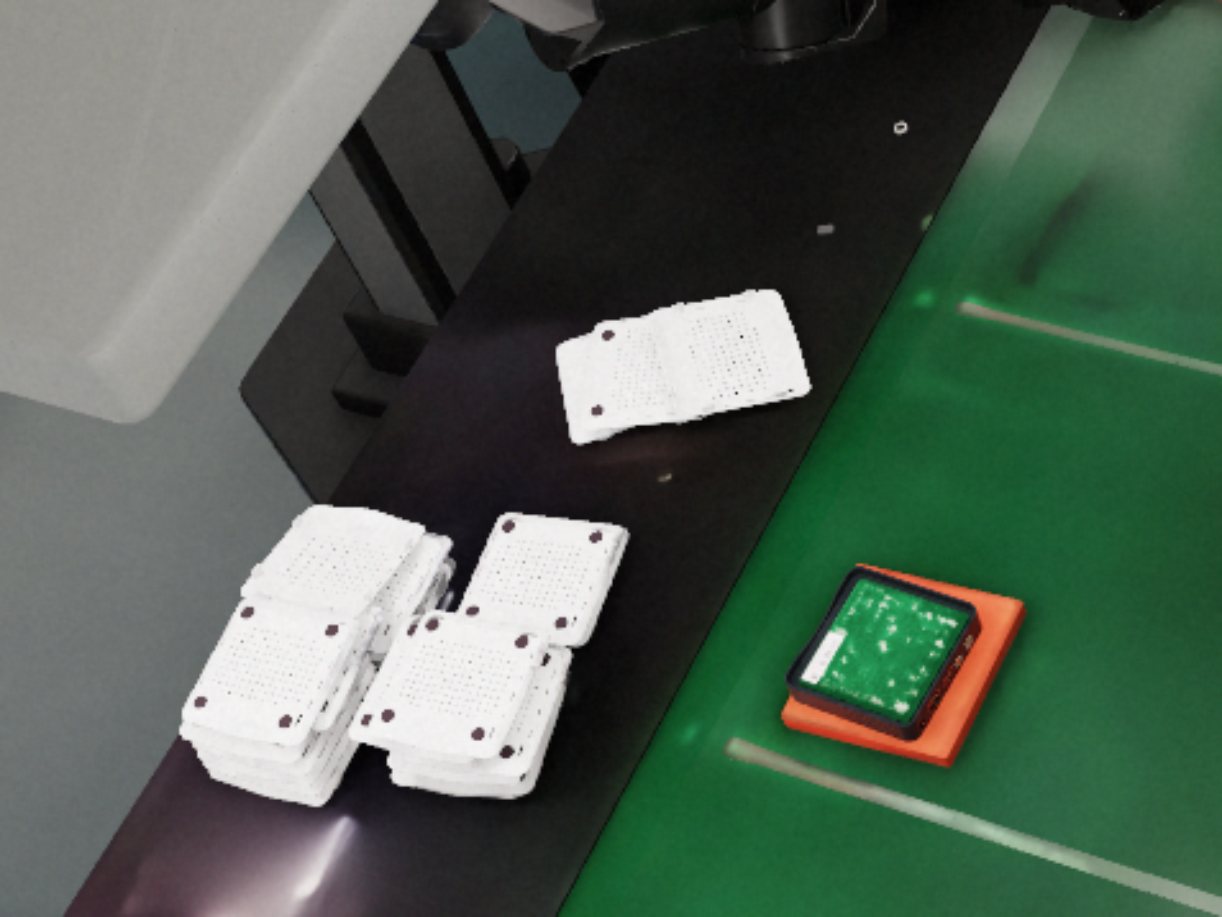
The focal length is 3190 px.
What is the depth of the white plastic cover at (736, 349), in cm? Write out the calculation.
Actual size ≈ 10.2 cm
Endpoints: (661, 365), (796, 338)
Apparent size = √((796 − 661)² + (365 − 338)²) = 138 px
Distance from the camera = focal length × actual size ÷ apparent size = 3190 × 10.2 ÷ 138 = 235.8 cm
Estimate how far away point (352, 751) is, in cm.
222.0
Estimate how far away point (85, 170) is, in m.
1.057
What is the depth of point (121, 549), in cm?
341.7
